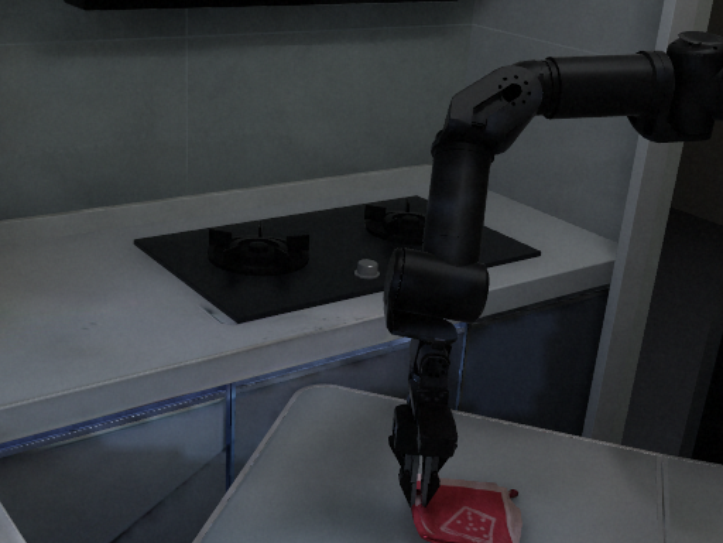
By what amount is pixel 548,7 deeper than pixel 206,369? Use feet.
2ft.
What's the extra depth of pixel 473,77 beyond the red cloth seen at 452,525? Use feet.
4ft.
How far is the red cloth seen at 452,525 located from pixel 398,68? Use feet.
4ft.
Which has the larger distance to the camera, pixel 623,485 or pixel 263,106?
Pixel 263,106.
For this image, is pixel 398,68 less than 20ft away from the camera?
Yep.
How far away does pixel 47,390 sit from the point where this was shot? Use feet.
4ft.
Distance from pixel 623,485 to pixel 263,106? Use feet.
4ft.
